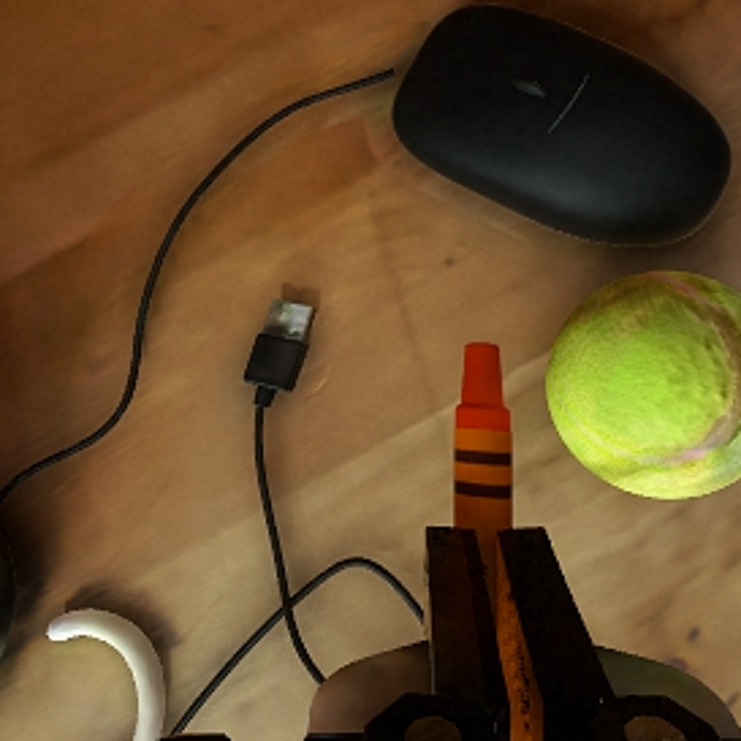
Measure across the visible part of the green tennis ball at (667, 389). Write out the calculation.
Physical size ≈ 6.0 cm
Edge pixels: (667, 272), (667, 499)
Size in pixels = 499 - 272 = 227 px
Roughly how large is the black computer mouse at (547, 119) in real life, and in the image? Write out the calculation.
Physical size ≈ 10.6 cm
Edge pixels: (416, 54), (716, 204)
Size in pixels = √((716 - 416)² + (204 - 54)²) = 335 px
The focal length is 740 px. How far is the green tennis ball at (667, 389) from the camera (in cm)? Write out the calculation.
Distance = focal length · physical size / size in pixels = 740 · 6.0 / 227 = 19.6 cm
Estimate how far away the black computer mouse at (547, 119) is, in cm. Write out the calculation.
Distance = focal length · physical size / size in pixels = 740 · 10.6 / 335 = 23.4 cm
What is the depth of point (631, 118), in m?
0.220
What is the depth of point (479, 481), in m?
0.104
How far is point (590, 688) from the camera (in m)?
0.071
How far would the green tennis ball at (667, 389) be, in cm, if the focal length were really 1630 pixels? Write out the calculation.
Distance = focal length · physical size / size in pixels = 1630 · 6.0 / 227 = 43.1 cm
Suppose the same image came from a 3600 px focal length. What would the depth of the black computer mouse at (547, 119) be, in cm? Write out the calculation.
Distance = focal length · physical size / size in pixels = 3600 · 10.6 / 335 = 113.9 cm
